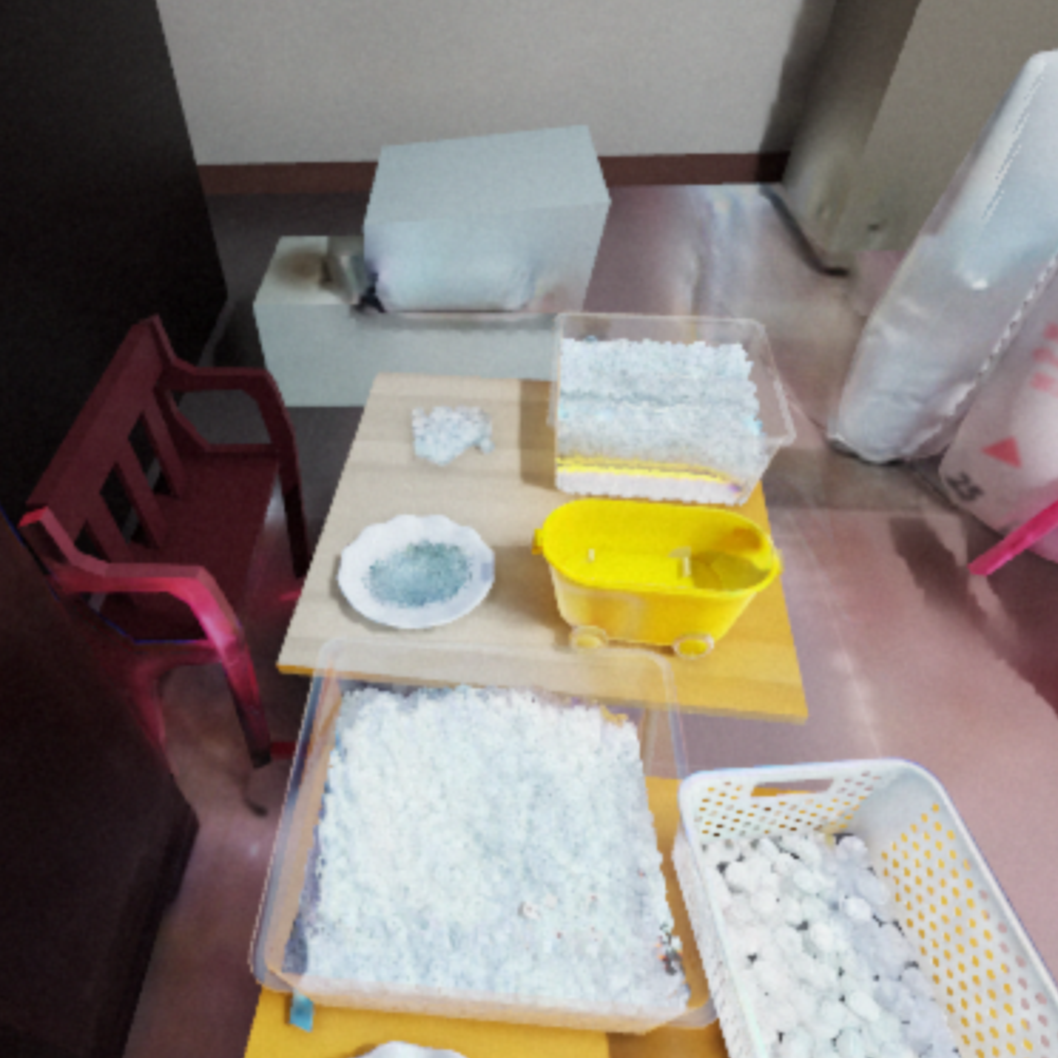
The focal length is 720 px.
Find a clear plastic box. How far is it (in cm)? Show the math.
Position in the image: (678, 846)
Edges: (279, 823), (702, 844)
Apparent size = sqrt((702 - 279)**2 + (844 - 823)**2) = 424 px
True size ~ 30.8 cm
Distance from the camera = focal length * true size / apparent size = 720 * 30.8 / 424 = 52.3 cm
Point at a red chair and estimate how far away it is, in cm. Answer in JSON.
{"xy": [177, 604], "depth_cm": 105.7}
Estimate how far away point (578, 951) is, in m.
0.51
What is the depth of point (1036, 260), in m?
1.45
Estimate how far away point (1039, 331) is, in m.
1.45
